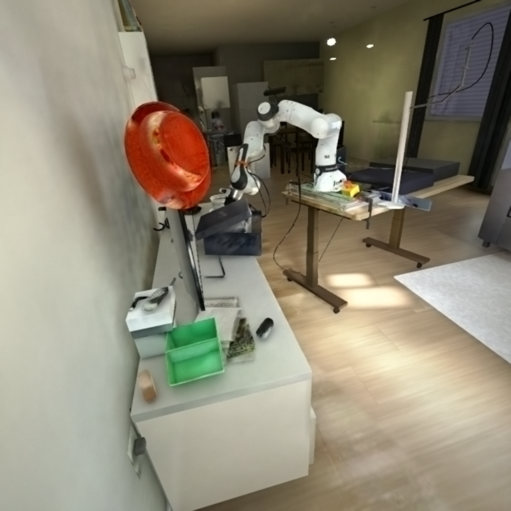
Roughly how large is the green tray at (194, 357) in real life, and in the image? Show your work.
Real span ≈ 14.2 cm
Edges: (166, 358), (220, 344)
Apparent span = sqrt((220 - 166)^2 + (358 - 344)^2) = 56 px
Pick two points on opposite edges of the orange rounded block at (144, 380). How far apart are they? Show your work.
Real span ≈ 7.4 cm
Edges: (141, 370), (151, 400)
Apparent span = sqrt((151 - 141)^2 + (400 - 370)^2) = 32 px
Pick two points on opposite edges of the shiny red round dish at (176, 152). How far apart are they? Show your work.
Real span ≈ 18.9 cm
Edges: (133, 172), (203, 137)
Apparent span = sqrt((203 - 133)^2 + (172 - 137)^2) = 78 px
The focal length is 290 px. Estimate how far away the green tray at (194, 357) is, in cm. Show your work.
Depth = focal length * real span / apparent span = 290 * 14.2 / 56 = 73.5 cm
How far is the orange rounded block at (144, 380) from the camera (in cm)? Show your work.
Depth = focal length * real span / apparent span = 290 * 7.4 / 32 = 67.1 cm
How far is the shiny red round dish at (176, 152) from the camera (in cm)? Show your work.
Depth = focal length * real span / apparent span = 290 * 18.9 / 78 = 70.3 cm
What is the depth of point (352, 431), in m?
1.201
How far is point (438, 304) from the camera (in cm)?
187.3
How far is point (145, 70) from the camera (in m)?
2.029
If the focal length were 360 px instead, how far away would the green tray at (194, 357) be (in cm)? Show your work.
Depth = focal length * real span / apparent span = 360 * 14.2 / 56 = 91.3 cm
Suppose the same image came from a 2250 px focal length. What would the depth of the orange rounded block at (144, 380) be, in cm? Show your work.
Depth = focal length * real span / apparent span = 2250 * 7.4 / 32 = 520.3 cm
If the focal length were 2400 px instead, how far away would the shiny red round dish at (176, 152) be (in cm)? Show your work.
Depth = focal length * real span / apparent span = 2400 * 18.9 / 78 = 581.5 cm
